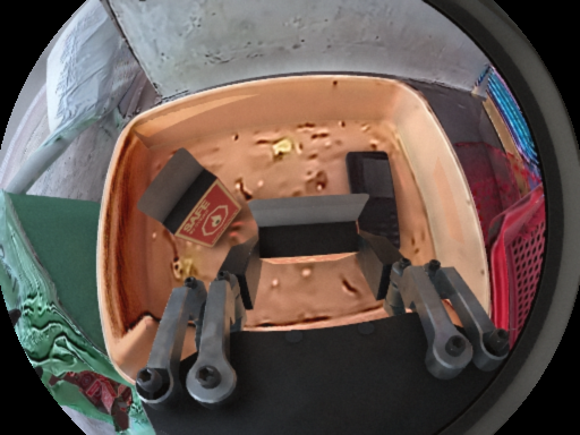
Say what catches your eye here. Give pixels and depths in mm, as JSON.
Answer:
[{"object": "open red box", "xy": [177, 188], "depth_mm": 143}, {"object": "pale sack", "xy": [104, 83], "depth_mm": 365}]

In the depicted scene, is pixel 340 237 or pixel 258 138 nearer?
pixel 340 237

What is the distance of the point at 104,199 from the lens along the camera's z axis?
0.177 m

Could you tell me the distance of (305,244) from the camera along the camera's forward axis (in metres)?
0.115

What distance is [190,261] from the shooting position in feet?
0.690

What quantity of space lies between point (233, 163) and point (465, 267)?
0.297 metres

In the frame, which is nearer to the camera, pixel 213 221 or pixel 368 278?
pixel 368 278

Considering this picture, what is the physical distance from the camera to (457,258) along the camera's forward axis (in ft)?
0.569

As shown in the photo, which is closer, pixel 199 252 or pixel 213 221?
pixel 213 221

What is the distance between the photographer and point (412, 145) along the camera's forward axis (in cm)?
23.1

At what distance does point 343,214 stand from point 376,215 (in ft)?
0.370

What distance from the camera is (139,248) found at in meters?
0.214

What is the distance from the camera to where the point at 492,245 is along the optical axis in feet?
0.508

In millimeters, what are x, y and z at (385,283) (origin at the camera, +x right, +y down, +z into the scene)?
(42, 29, 81)

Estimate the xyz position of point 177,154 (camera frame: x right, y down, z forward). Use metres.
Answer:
(-0.080, -0.045, 0.126)

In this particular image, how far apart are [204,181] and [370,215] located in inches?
6.42

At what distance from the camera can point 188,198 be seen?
0.151 m

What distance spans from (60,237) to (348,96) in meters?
0.491
